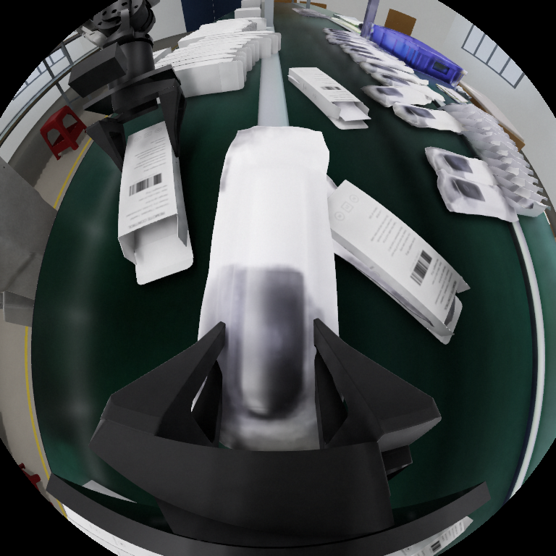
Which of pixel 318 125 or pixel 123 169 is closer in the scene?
pixel 123 169

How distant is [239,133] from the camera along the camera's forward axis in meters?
0.151

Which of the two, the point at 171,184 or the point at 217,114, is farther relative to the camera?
the point at 217,114

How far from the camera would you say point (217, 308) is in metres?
0.110

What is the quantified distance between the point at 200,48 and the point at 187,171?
0.369 m

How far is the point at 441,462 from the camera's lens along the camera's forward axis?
142 millimetres

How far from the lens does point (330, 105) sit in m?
0.254

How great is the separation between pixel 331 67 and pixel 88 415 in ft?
2.541

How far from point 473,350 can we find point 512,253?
222 mm

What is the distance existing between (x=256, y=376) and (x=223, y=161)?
0.755 feet

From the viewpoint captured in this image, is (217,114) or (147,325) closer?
(147,325)

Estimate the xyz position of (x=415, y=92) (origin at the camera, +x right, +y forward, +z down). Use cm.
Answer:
(33.3, 32.3, -44.9)

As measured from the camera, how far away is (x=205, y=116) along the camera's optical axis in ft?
0.838

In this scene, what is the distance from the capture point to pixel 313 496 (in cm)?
2.7

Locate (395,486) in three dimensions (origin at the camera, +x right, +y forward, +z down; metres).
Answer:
(0.128, 0.137, 0.227)

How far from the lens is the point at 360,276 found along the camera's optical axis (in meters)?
0.203

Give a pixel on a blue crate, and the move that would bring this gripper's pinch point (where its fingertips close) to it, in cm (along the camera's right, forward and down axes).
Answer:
[409,64], offset (46.7, 29.6, -77.6)

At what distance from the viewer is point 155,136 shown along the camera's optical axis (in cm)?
19.1

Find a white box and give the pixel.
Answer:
[320, 89]
